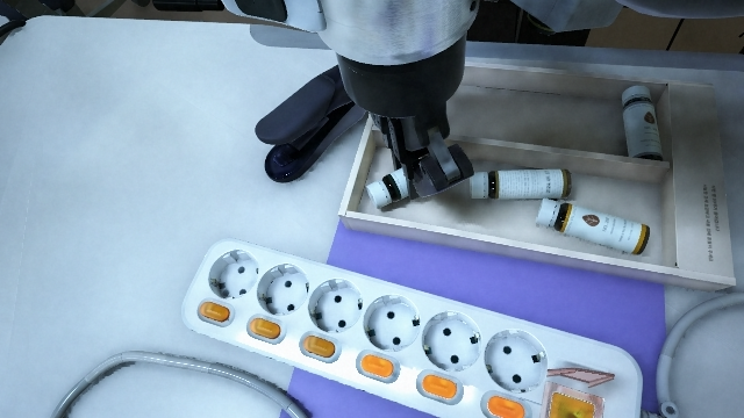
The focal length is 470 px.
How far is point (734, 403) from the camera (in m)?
0.311
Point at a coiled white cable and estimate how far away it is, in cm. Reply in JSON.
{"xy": [674, 332], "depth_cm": 32.7}
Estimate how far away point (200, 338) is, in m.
0.378
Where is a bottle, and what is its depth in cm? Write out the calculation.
Position in the image: (395, 186)
Opposite edges: (389, 174), (401, 199)
Apparent size = √((401 - 389)² + (199 - 174)²) = 28 px
True size ≈ 2.4 cm
Depth = focal length × true size / apparent size = 470 × 2.4 / 28 = 40.3 cm
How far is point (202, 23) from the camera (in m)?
0.565
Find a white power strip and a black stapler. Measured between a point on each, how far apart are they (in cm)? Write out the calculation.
White power strip: at (293, 326), depth ≈ 32.9 cm
Black stapler: at (298, 117), depth ≈ 40.0 cm
Gap across the image ≈ 16.2 cm
Depth gap = 40.0 - 32.9 = 7.1 cm
Straight-line distance = √(gap across the image² + depth gap²) = √(16.2² + 7.1²) = 17.7 cm
